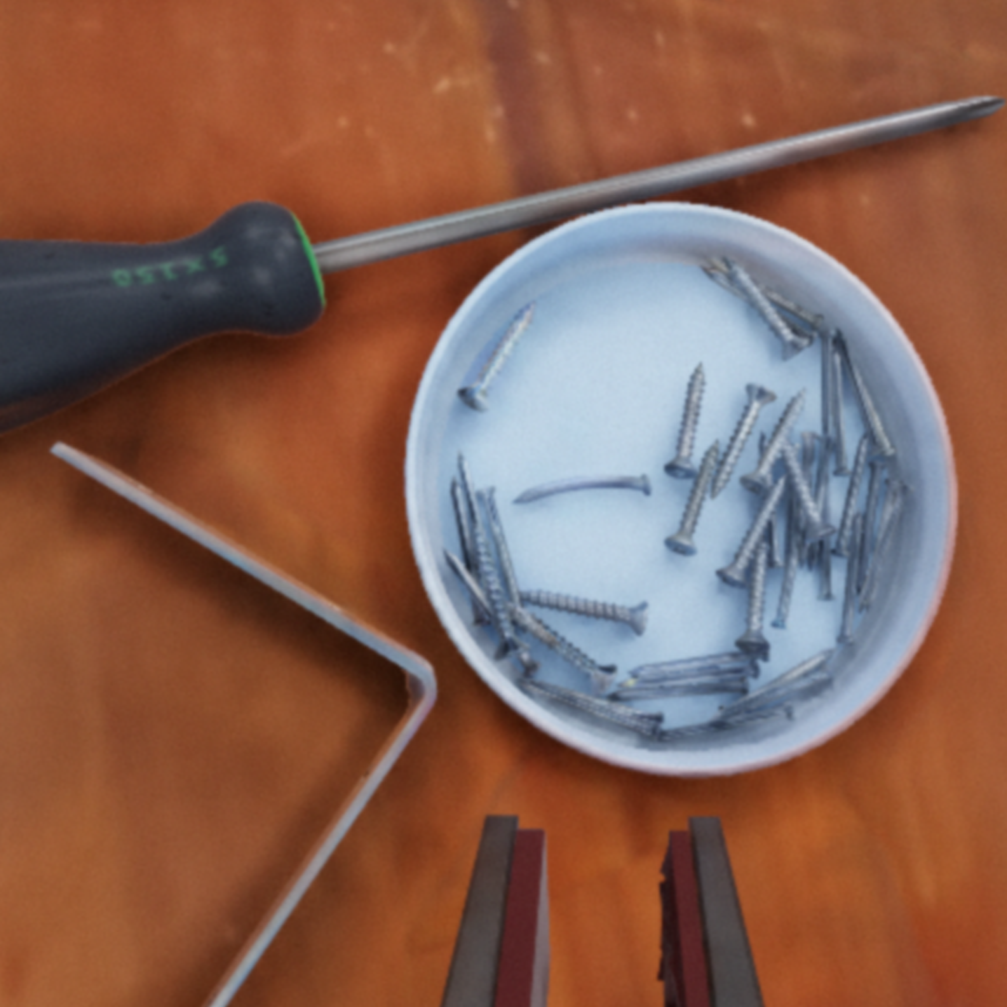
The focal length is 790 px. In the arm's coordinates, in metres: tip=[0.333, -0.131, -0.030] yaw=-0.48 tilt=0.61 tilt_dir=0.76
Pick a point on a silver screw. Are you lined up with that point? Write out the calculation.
Silver screw: at (703, 484)
Where the gripper would land, going straight down: (544, 799)
Offset right in the picture ≈ 0.027 m
Offset up in the picture ≈ 0.054 m
Picture right, in the arm's axes = (cos(yaw), sin(yaw)) = (cos(-0.48), sin(-0.48)) = (0.887, -0.462)
Picture up, in the arm's axes = (-sin(yaw), cos(yaw)) = (0.462, 0.887)
Move = offset right × picture right + offset up × picture up = 0.027 × (0.887, -0.462) + 0.054 × (0.462, 0.887) = (0.049, 0.035) m
Goal = tip + move = (0.333, -0.131) + (0.049, 0.035) = (0.382, -0.096) m
Distance to move = √(0.049² + 0.035²) = 0.060 m
Lined up (within 0.02 m)? 0.060 ≥ 0.02, so no
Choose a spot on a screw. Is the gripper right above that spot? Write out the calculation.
Screw: at (742, 426)
Where the gripper would land, going straight down: (544, 799)
Offset right in the picture ≈ 0.035 m
Offset up in the picture ≈ 0.065 m
Picture right, in the arm's axes = (cos(yaw), sin(yaw)) = (cos(-0.48), sin(-0.48)) = (0.887, -0.462)
Picture up, in the arm's axes = (-sin(yaw), cos(yaw)) = (0.462, 0.887)
Move = offset right × picture right + offset up × picture up = 0.035 × (0.887, -0.462) + 0.065 × (0.462, 0.887) = (0.061, 0.041) m
Goal = tip + move = (0.333, -0.131) + (0.061, 0.041) = (0.394, -0.090) m
Distance to move = √(0.061² + 0.041²) = 0.073 m
Lined up (within 0.02 m)? 0.073 ≥ 0.02, so no
